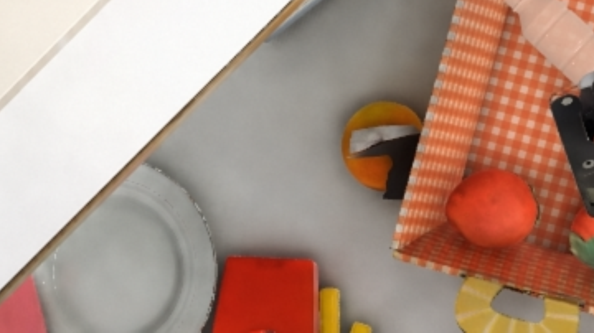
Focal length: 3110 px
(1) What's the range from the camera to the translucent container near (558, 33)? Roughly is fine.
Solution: 2.1 m
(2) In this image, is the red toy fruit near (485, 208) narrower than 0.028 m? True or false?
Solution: false
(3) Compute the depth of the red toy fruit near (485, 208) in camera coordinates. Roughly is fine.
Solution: 2.0 m
